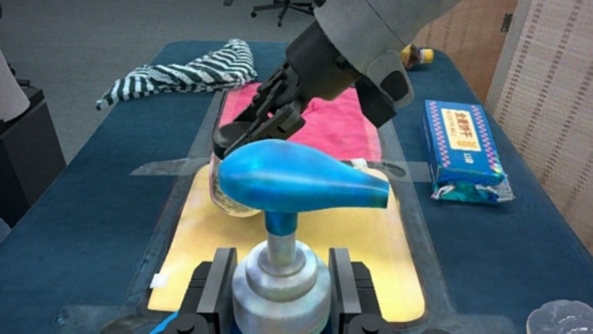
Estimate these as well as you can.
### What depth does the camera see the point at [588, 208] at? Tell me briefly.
Roughly 36.1 inches.

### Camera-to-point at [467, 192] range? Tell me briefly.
23.5 inches from the camera.

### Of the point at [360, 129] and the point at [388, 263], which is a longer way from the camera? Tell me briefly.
I'd go with the point at [360, 129].

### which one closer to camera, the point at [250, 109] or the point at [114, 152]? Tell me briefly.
The point at [250, 109] sits closer.

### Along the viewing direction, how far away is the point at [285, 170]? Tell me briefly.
Depth: 4.8 inches.

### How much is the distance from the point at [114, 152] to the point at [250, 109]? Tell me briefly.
I get 11.4 inches.

